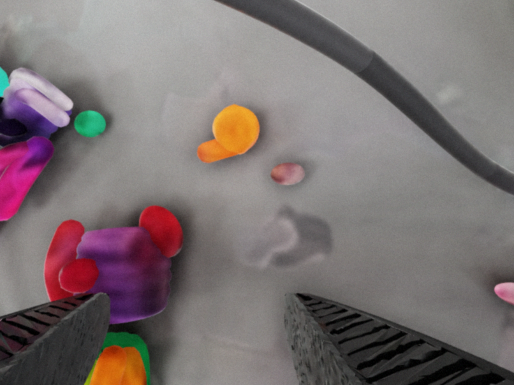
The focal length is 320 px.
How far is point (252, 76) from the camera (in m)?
0.125
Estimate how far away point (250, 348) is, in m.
0.104
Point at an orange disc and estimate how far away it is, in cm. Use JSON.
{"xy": [236, 135], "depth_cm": 10.2}
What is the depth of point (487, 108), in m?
0.104
